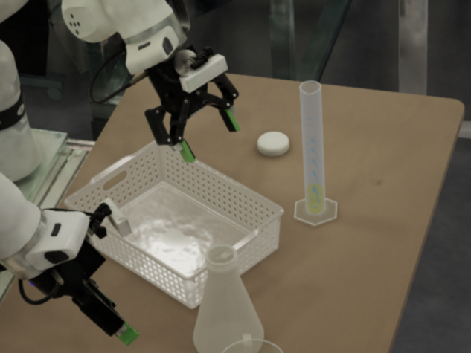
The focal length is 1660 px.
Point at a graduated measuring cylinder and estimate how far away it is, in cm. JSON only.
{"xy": [311, 206], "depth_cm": 263.5}
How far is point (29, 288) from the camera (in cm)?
255.4
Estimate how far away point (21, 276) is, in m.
2.158
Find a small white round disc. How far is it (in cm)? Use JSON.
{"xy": [276, 142], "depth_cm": 278.8}
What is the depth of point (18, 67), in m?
4.390
